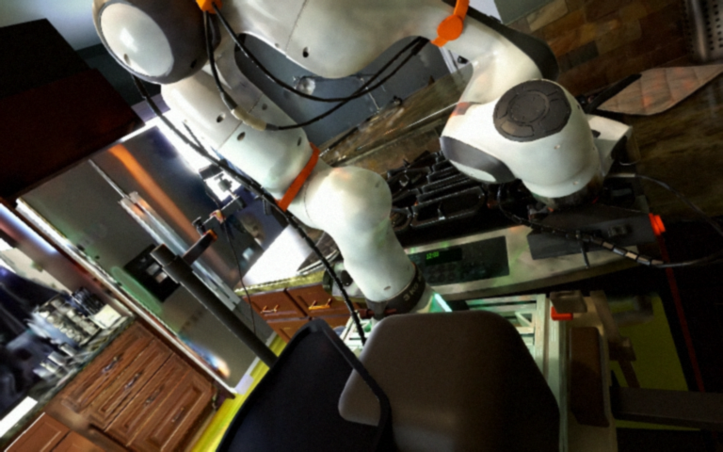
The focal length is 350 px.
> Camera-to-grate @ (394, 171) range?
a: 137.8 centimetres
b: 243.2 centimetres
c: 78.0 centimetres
a
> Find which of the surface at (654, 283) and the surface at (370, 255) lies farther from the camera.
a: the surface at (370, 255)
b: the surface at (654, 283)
b
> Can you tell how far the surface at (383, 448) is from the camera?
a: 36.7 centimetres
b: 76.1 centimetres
a
